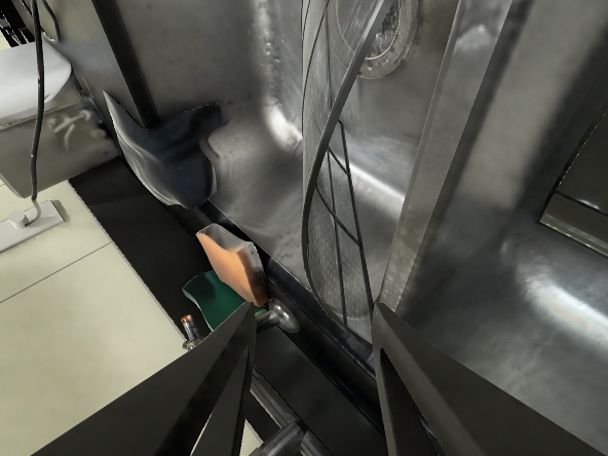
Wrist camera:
sideways move to the curved mesh panel near x=324, y=86 (millimetres) = right by 3
the orange sponge near x=250, y=278 left-right relation to gripper = left
distance from fingertips to the dark cloth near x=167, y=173 (millimetres) = 390
